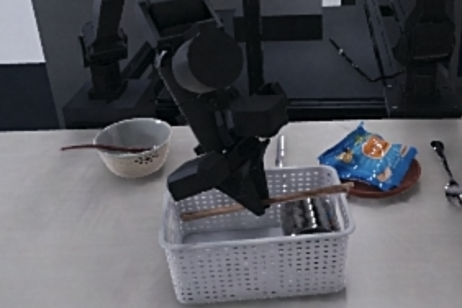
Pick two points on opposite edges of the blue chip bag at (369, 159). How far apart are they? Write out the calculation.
Real size ~ 10.6 cm
Edge pixels: (337, 143), (402, 175)
Size in the image = sqrt((402 - 337)**2 + (175 - 143)**2) = 72 px
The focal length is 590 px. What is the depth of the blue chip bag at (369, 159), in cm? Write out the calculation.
Distance = focal length * real size / size in the image = 590 * 10.6 / 72 = 86.9 cm
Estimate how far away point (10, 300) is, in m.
0.710
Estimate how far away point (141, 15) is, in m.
0.639
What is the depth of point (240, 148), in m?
0.684
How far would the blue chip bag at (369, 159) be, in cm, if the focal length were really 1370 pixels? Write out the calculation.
Distance = focal length * real size / size in the image = 1370 * 10.6 / 72 = 201.7 cm
